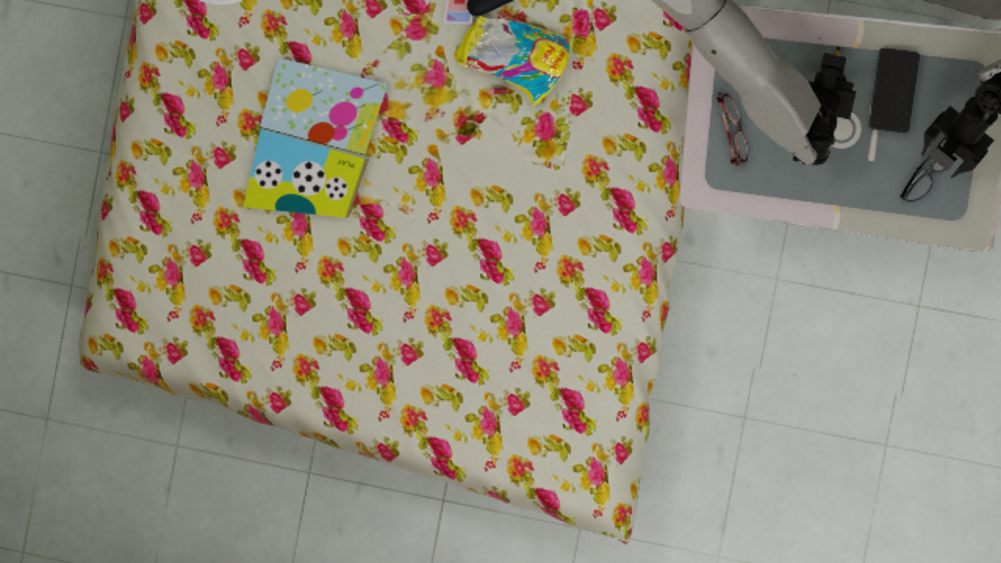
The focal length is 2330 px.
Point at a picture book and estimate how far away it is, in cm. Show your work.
Location: (310, 179)
Edge pixels: (251, 167), (356, 193)
Size in pixels = sqrt((356 - 251)^2 + (193 - 167)^2) = 108 px
True size ≈ 22.3 cm
Depth = focal length * true size / size in pixels = 2330 * 22.3 / 108 = 481.1 cm
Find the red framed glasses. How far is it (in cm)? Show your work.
Location: (728, 102)
Edge pixels: (725, 93), (741, 164)
Size in pixels = sqrt((741 - 725)^2 + (164 - 93)^2) = 73 px
True size ≈ 13.7 cm
Depth = focal length * true size / size in pixels = 2330 * 13.7 / 73 = 437.3 cm
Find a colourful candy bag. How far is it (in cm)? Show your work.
Location: (529, 55)
Edge pixels: (470, 27), (560, 78)
Size in pixels = sqrt((560 - 470)^2 + (78 - 27)^2) = 103 px
True size ≈ 21.5 cm
Depth = focal length * true size / size in pixels = 2330 * 21.5 / 103 = 486.4 cm
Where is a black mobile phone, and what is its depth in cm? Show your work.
Location: (895, 61)
Edge pixels: (888, 131), (900, 50)
Size in pixels = sqrt((900 - 888)^2 + (131 - 50)^2) = 82 px
True size ≈ 15.3 cm
Depth = focal length * true size / size in pixels = 2330 * 15.3 / 82 = 434.7 cm
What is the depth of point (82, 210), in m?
5.196
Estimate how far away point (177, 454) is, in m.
5.168
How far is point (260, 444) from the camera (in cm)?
514.2
